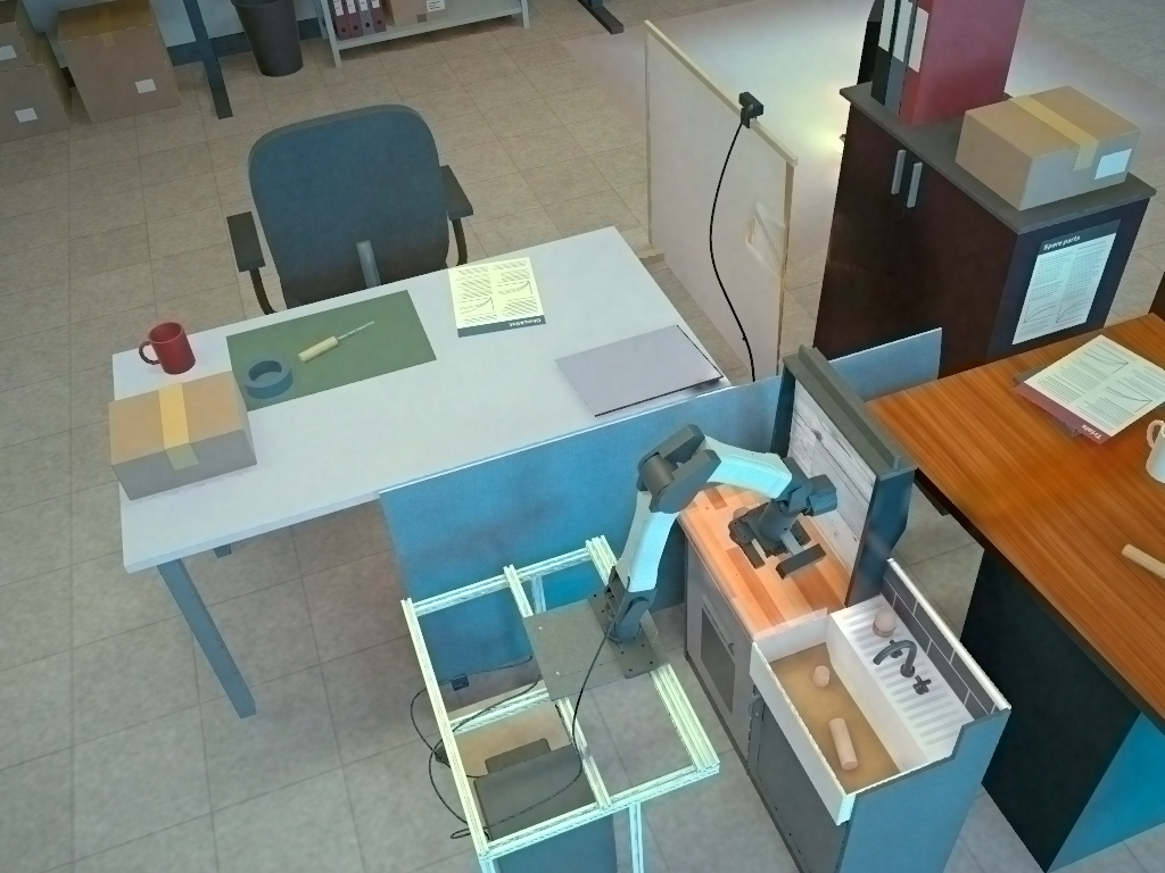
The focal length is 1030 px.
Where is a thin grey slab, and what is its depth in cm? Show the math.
Pixel: (612, 370)
Edges: (574, 388), (700, 350)
Size in the image = sqrt((700 - 574)^2 + (388 - 350)^2) = 132 px
Physical size: about 30.3 cm
Distance = focal length * physical size / size in the image = 1030 * 30.3 / 132 = 236.4 cm
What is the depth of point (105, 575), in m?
2.896
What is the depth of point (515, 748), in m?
2.206
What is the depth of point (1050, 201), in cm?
227.1
